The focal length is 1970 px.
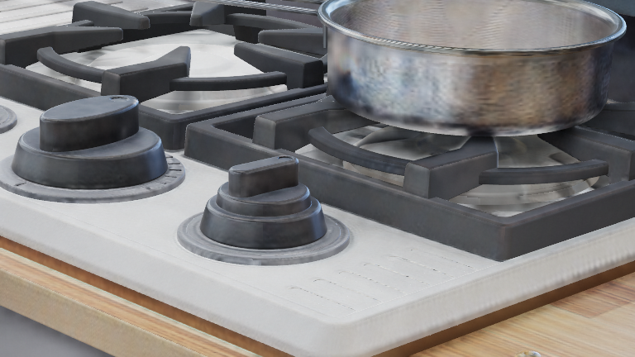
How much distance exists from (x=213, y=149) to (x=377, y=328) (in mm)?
141

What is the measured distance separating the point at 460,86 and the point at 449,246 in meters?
0.06

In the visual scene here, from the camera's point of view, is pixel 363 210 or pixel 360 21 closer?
pixel 363 210

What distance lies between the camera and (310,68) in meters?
0.69

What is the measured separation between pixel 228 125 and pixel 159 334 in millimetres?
135

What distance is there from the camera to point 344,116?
0.63 meters

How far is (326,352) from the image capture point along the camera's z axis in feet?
1.63

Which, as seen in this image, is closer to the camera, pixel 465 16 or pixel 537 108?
pixel 537 108

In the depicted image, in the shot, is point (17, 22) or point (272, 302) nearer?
point (272, 302)

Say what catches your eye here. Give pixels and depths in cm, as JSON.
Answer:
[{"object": "stove knob", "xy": [94, 128], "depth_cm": 60.1}]

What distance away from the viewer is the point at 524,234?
0.55 m

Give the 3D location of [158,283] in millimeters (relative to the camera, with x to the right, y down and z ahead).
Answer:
(-43, 29, 538)

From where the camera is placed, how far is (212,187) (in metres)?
0.61

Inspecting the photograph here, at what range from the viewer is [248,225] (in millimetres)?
546

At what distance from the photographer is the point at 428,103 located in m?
0.59

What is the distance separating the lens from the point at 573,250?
0.56 metres

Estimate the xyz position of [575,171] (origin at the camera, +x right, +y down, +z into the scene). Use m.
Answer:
(0.077, -0.002, 0.589)

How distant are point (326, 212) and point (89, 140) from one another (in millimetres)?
77
